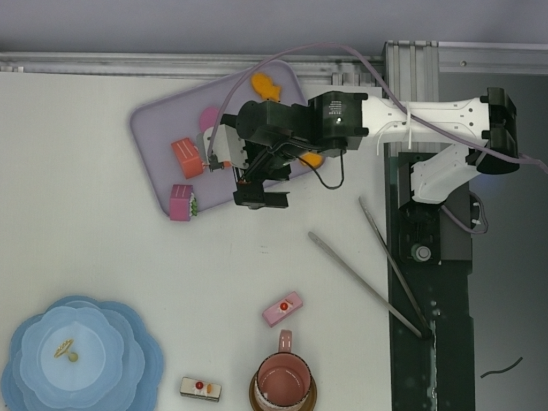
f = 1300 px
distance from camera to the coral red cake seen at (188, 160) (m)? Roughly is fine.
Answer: 2.2 metres
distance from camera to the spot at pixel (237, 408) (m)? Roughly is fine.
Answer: 2.1 metres
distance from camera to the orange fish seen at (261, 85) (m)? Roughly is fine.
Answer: 2.3 metres
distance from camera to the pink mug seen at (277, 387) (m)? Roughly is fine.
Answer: 2.1 metres
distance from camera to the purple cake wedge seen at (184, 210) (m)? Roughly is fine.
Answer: 2.2 metres
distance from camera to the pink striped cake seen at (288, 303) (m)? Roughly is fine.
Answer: 2.2 metres
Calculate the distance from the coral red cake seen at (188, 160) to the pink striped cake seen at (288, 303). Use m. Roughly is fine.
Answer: 0.3 metres
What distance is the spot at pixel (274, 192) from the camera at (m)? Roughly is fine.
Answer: 2.0 metres
